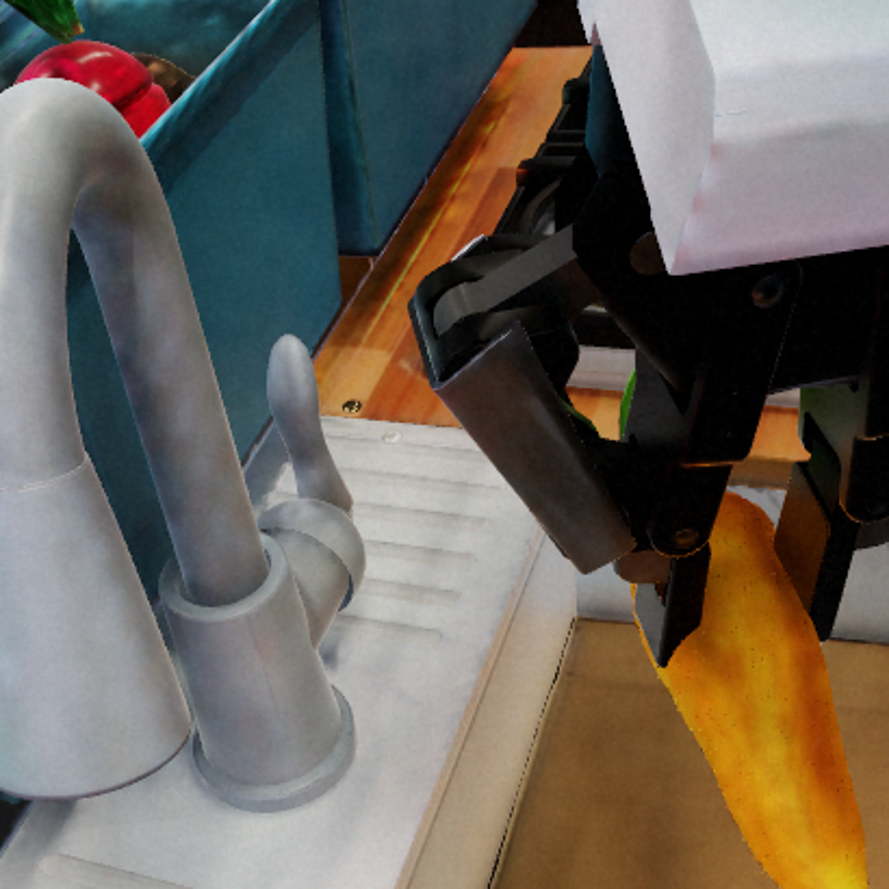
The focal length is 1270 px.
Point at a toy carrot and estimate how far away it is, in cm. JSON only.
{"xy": [755, 720], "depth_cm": 25.5}
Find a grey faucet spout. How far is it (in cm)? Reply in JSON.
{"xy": [57, 677], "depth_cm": 20.6}
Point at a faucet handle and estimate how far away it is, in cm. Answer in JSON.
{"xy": [282, 391], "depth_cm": 34.6}
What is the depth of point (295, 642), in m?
0.339
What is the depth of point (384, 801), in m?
0.365
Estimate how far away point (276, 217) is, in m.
0.395
